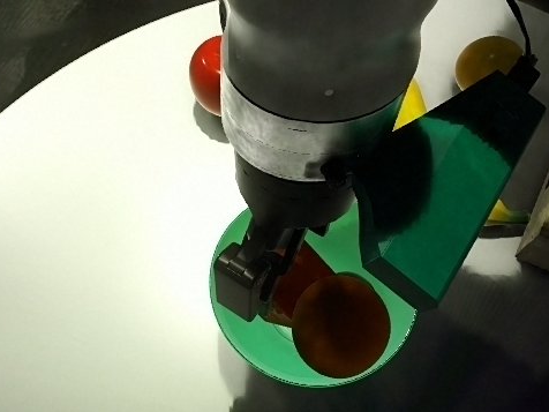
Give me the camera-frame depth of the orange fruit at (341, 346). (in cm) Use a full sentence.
The orange fruit at (341, 346) has a depth from the camera of 41.8 centimeters.
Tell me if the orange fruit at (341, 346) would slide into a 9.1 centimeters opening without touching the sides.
yes
